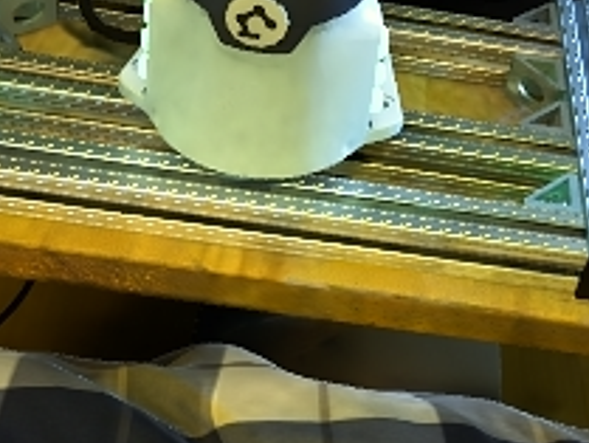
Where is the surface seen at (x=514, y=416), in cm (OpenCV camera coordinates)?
(15.5, 13.6, 72.7)

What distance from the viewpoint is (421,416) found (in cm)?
69.6

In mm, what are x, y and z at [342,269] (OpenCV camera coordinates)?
(31, 30, 650)

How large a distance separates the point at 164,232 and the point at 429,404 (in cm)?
21.8

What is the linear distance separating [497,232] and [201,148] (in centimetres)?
18.9

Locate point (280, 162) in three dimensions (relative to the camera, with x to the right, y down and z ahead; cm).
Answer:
(-0.8, -3.6, 62.6)

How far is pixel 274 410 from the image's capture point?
27.28 inches

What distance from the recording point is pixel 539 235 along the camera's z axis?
2.074ft

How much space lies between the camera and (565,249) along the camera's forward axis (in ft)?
2.053

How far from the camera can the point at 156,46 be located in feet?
2.059

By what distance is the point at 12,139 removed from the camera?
0.650 meters

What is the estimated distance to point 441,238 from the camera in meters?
0.628

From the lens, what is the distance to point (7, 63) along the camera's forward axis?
704 millimetres

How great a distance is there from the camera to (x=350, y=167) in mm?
701
